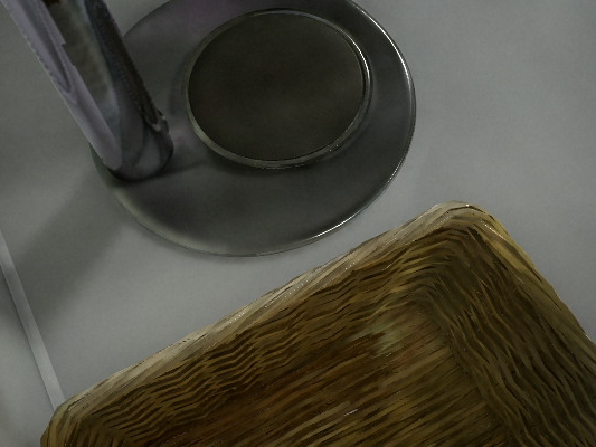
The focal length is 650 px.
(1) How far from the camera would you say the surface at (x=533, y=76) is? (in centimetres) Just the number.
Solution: 43.9
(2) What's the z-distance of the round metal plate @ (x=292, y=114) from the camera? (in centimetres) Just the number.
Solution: 42.4
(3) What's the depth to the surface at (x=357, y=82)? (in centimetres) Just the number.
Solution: 43.3
